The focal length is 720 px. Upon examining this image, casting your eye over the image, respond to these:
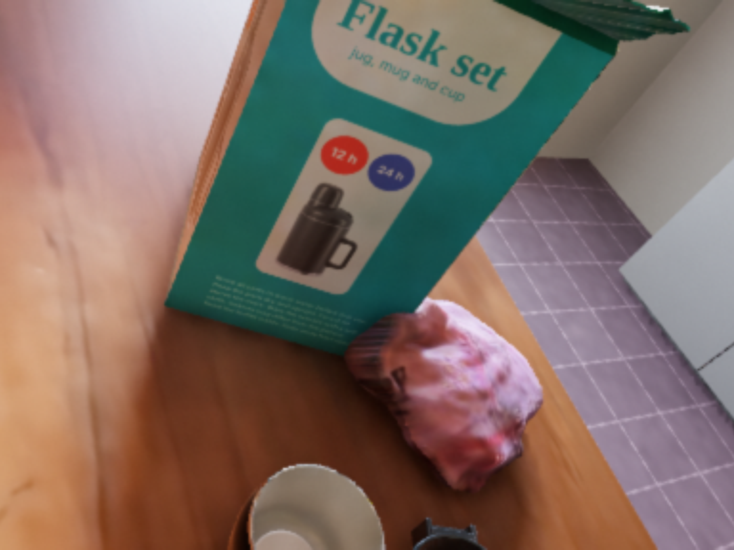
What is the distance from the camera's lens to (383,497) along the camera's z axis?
17.84 inches

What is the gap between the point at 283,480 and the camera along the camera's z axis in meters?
0.378

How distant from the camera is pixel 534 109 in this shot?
0.367 metres

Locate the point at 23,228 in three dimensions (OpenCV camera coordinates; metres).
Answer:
(-0.227, -0.031, 0.465)

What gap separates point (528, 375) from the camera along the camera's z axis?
1.723ft

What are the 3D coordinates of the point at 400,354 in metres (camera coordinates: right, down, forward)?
(0.022, 0.052, 0.470)

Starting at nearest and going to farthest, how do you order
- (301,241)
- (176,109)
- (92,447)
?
1. (92,447)
2. (301,241)
3. (176,109)

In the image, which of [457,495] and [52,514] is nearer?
[52,514]

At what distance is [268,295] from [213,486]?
12.6 centimetres

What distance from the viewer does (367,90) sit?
14.09 inches

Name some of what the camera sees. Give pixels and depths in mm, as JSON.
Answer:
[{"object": "pink cloth", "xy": [427, 371], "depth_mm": 470}, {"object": "flask box", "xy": [411, 119], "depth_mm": 370}]

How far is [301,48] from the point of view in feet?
1.119

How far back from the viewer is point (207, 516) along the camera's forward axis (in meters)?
0.394

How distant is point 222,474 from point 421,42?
0.263 metres

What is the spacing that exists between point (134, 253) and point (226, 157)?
144mm

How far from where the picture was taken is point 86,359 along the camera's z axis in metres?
0.423

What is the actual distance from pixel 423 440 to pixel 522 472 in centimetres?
9.3

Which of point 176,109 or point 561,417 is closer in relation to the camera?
point 561,417
